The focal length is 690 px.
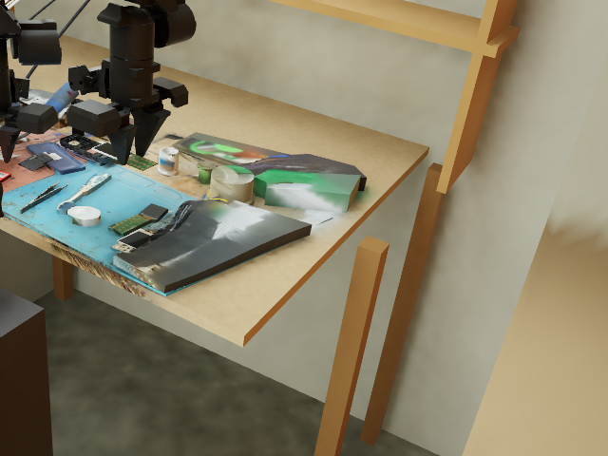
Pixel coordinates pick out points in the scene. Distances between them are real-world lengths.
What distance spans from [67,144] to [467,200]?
812 mm

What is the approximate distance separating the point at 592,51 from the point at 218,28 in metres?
0.80

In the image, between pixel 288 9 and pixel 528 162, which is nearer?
pixel 528 162

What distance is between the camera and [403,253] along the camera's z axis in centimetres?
159.0

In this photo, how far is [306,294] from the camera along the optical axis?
5.790ft

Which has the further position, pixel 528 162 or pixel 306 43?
pixel 306 43

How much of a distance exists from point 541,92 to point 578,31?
126mm

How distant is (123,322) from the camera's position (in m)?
2.06

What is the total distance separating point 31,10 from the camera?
1798 millimetres

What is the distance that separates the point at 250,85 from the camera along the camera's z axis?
62.72 inches

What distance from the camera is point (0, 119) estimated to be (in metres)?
1.22

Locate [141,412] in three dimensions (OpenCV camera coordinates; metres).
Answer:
(-0.418, 0.474, 1.765)

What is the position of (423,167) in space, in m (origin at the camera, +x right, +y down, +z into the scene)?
(0.257, -0.130, 1.483)

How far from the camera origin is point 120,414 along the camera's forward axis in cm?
175.0

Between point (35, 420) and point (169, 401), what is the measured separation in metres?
0.94

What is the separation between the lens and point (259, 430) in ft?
5.80

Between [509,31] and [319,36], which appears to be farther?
[319,36]
